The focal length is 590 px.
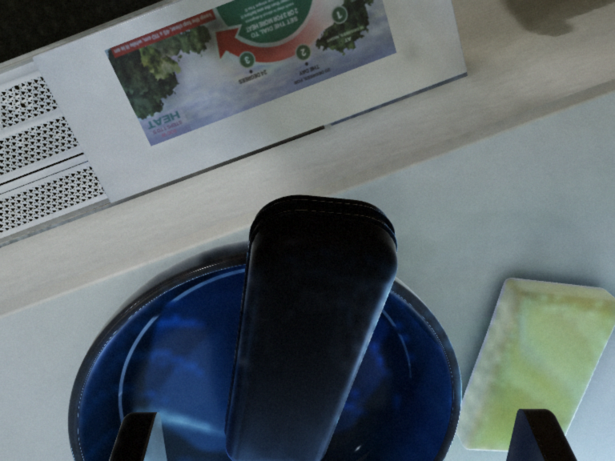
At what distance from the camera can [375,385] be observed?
0.335m

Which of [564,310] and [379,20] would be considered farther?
[379,20]

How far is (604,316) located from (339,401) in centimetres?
17.3

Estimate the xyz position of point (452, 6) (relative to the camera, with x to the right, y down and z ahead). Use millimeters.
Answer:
(109, -169, 442)

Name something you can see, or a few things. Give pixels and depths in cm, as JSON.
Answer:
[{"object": "black elongated case", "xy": [292, 398], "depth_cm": 26.4}]

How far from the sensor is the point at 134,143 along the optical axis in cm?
45.3

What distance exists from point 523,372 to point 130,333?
0.225 meters

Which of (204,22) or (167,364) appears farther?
(204,22)

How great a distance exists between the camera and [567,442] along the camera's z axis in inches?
4.55

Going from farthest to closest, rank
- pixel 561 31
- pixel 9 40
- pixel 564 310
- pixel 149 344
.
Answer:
pixel 9 40, pixel 561 31, pixel 564 310, pixel 149 344

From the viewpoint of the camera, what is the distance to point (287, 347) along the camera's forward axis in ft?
0.778

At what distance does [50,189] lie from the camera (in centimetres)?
46.3

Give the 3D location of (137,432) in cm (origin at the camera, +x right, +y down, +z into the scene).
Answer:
(-3.4, 4.1, 11.8)

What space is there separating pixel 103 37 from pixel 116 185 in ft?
0.368

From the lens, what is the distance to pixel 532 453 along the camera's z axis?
11.7 centimetres

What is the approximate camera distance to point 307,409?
0.890 feet

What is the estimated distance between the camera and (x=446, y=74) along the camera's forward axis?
463 millimetres

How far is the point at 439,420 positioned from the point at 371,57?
0.274 metres
